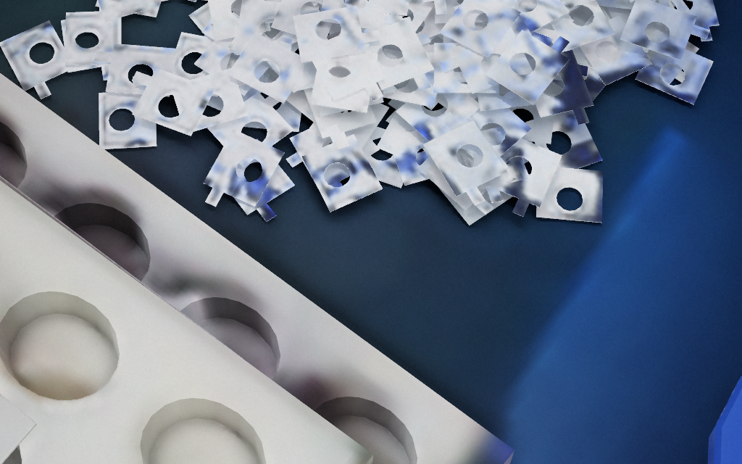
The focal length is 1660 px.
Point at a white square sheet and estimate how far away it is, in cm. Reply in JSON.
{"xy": [545, 64], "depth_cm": 40.2}
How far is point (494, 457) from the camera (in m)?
0.36
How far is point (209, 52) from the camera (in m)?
0.41
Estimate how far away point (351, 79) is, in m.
0.40
